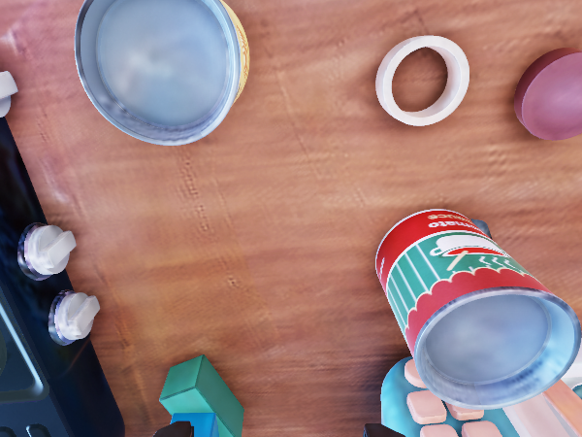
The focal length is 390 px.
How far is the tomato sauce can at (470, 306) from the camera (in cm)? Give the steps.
True span ≈ 6.6 cm
Opposite edges: (415, 364), (516, 261)
Span in pixels = sqrt((516 - 415)^2 + (364 - 261)^2) = 144 px
Distance = focal length * true span / span in pixels = 390 * 6.6 / 144 = 17.9 cm
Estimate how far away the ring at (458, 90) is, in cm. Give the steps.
True span ≈ 4.1 cm
Opposite edges: (422, 35), (422, 125)
Span in pixels = 125 - 35 = 90 px
Distance = focal length * true span / span in pixels = 390 * 4.1 / 90 = 17.8 cm
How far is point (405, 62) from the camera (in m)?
0.20
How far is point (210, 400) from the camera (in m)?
0.26
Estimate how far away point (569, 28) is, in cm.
18.9
